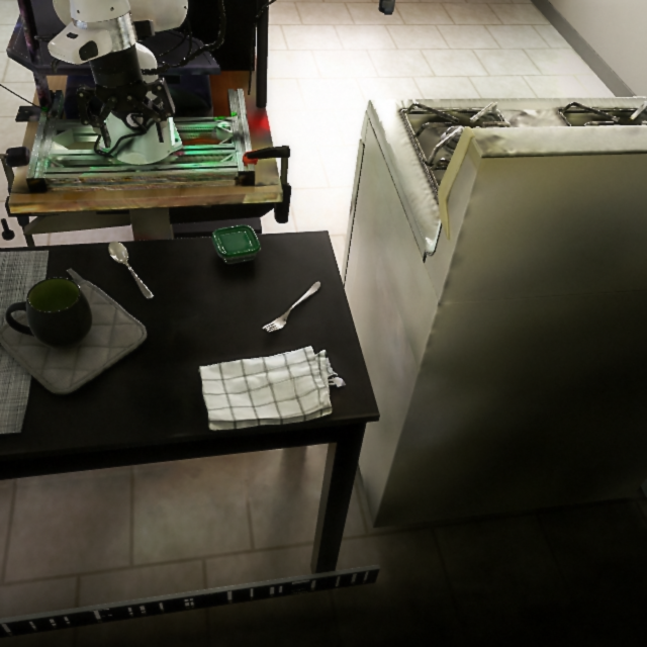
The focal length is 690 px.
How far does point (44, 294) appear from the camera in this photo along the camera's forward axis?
1.212 meters

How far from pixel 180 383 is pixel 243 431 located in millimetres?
148

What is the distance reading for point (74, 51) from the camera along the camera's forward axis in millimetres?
987

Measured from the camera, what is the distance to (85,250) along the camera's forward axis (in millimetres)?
1417

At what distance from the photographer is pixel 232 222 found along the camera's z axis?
2353 mm

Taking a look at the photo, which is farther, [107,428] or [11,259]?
[11,259]

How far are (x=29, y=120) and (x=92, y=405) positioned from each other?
3.044 feet

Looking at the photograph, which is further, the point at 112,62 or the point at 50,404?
the point at 50,404

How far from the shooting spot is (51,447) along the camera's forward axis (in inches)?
43.25

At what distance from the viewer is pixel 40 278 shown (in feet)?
4.427

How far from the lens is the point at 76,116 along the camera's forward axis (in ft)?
5.575

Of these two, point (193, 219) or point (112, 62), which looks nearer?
point (112, 62)

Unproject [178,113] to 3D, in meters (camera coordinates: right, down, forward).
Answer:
(-0.366, -0.529, 1.733)

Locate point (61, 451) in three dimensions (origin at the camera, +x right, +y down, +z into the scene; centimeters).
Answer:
(-42.2, 20.6, 110.3)

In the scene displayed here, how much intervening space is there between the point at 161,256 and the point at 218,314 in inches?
8.16

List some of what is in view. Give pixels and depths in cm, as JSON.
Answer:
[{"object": "white checked towel", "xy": [241, 387], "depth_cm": 119.0}, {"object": "silver utensil", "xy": [120, 254], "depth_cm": 141.3}, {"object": "black mug", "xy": [50, 298], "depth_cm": 122.6}]

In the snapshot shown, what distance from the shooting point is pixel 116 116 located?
4.909ft

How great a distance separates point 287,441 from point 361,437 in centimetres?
13.7
